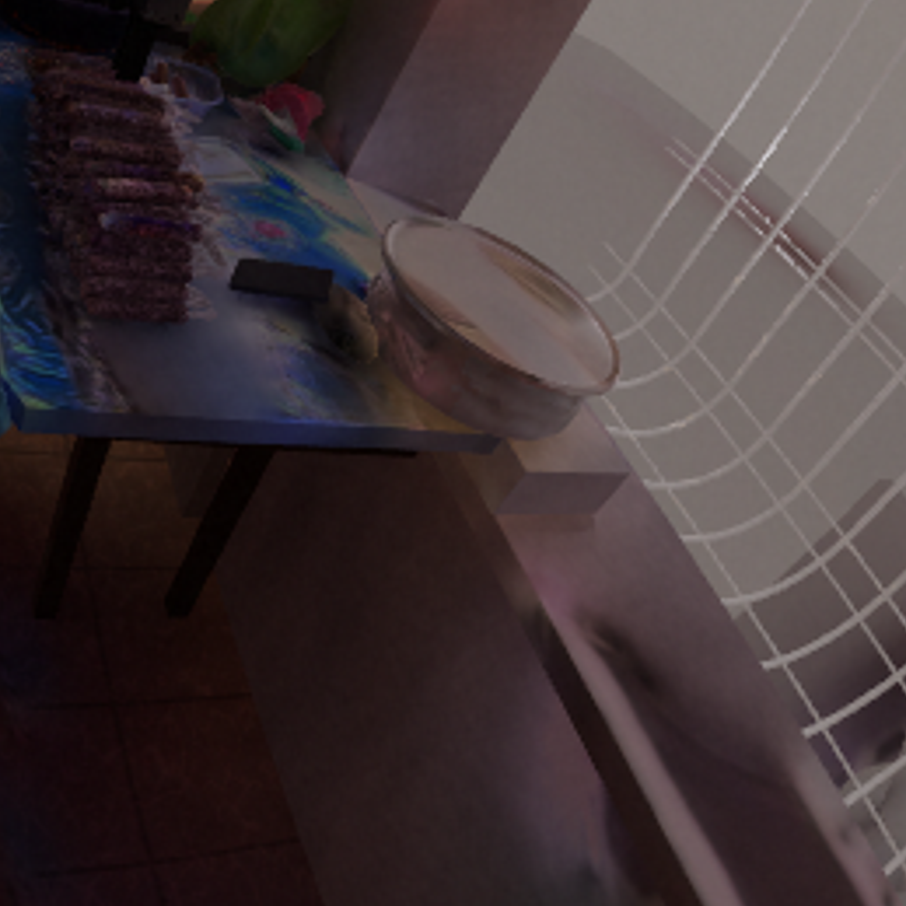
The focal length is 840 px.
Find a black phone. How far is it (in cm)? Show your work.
Location: (274, 278)
Endpoints: (231, 272), (332, 287)
Apparent size = √((332 - 231)² + (287 - 272)²) = 102 px
True size ≈ 11.7 cm
Depth = focal length · true size / apparent size = 840 · 11.7 / 102 = 96.4 cm
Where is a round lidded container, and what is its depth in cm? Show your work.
Location: (512, 302)
Endpoints: (386, 227), (616, 381)
Apparent size = √((616 - 386)² + (381 - 227)²) = 277 px
True size ≈ 32.6 cm
Depth = focal length · true size / apparent size = 840 · 32.6 / 277 = 98.9 cm
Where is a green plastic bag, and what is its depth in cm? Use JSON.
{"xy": [288, 19], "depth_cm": 135.0}
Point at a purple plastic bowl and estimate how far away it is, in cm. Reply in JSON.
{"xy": [71, 19], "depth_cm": 120.8}
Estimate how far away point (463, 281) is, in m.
0.94
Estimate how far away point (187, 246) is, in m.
0.82
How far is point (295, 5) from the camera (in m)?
1.35
